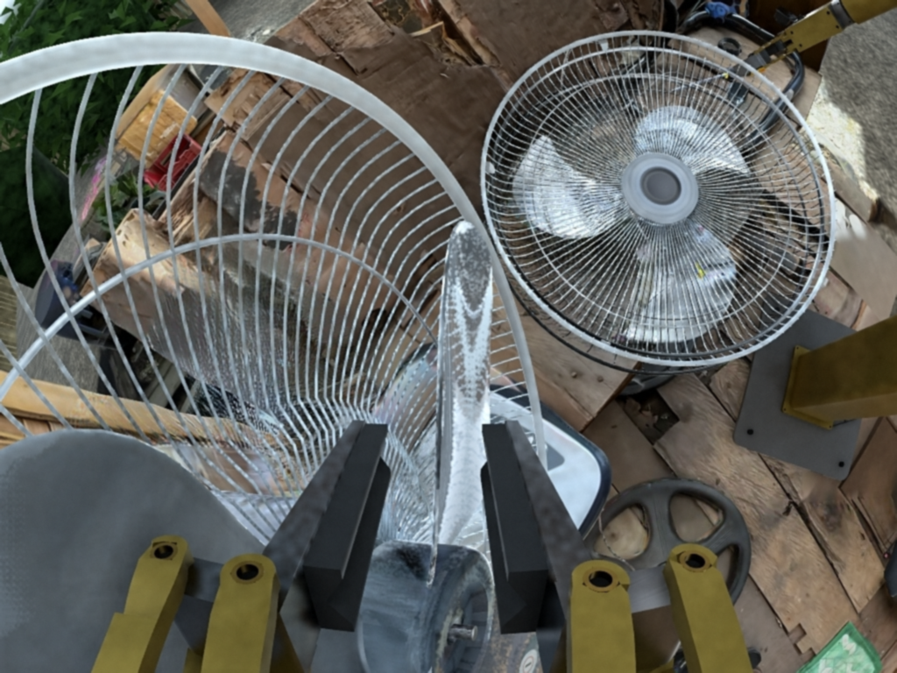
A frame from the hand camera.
The surface at (x=474, y=519) — how much sideways and how much up or down to line up?
3.5 centimetres to the right; 23.8 centimetres down
How far to go forward till I'm level with the white desk fan at (x=561, y=460)?
33.1 centimetres
Is the white desk fan at (x=561, y=460) sitting left or right of the fingertips?
Right
Is the surface at (x=457, y=554) within 4 centimetres of the gripper's line of approach?
Nope
How far is the surface at (x=537, y=417) from my fingertips?
26.0 centimetres
